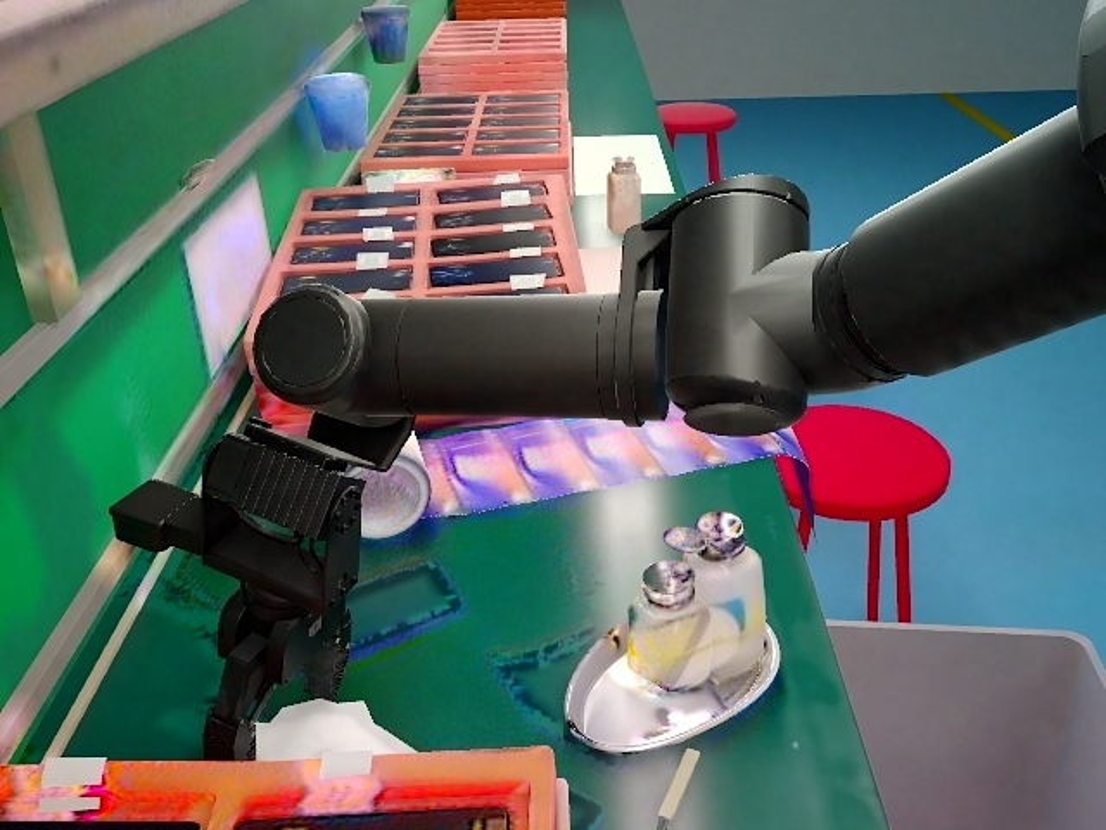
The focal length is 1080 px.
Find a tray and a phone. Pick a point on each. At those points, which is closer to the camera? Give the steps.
Tray: at (464, 163), depth ≈ 193.1 cm
Phone: at (517, 267), depth ≈ 137.4 cm
Depths: 137.4 < 193.1
Answer: phone
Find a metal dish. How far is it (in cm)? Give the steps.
Position in the image: (619, 718)
Opposite edges: (568, 685), (765, 690)
Span in pixels = √((765 - 568)² + (690 - 685)²) = 197 px
Real span ≈ 15.0 cm
Distance = focal length · real span / span in pixels = 1080 · 15.0 / 197 = 82.2 cm
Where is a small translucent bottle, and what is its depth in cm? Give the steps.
Position in the image: (671, 649)
Opposite edges: (629, 644), (711, 644)
Span in pixels = 711 - 629 = 82 px
Real span ≈ 6.4 cm
Distance = focal length · real span / span in pixels = 1080 · 6.4 / 82 = 84.3 cm
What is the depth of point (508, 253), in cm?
141.6
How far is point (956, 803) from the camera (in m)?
1.32
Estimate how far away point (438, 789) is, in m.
0.62
